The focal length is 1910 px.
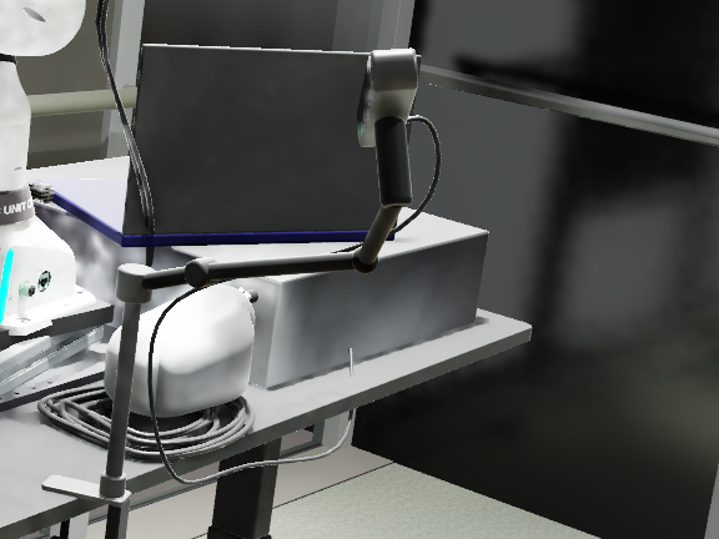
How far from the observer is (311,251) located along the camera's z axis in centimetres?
214.5

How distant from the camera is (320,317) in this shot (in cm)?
208.6

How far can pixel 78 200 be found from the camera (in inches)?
85.11

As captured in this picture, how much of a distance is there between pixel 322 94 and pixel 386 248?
0.661 feet

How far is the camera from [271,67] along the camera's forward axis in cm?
208.0

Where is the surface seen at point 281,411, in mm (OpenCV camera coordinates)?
(-81, 147, 1974)

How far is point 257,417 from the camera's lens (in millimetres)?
1946

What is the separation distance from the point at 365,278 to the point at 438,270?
6.35 inches

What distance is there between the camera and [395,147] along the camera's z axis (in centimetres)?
140.0

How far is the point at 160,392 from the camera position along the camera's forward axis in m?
1.853

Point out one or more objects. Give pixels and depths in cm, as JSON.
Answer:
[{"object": "cable coil", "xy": [88, 396], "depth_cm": 190.4}]

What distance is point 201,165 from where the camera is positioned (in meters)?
2.069

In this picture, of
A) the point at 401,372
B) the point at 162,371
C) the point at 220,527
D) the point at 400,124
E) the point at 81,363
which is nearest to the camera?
the point at 400,124

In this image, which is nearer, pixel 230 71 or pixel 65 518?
pixel 65 518

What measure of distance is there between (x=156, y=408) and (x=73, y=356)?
0.636ft

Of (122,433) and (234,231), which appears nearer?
(122,433)

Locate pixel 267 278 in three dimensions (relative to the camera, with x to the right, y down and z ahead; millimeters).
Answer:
(-97, 10, 2012)

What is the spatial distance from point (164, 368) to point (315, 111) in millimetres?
416
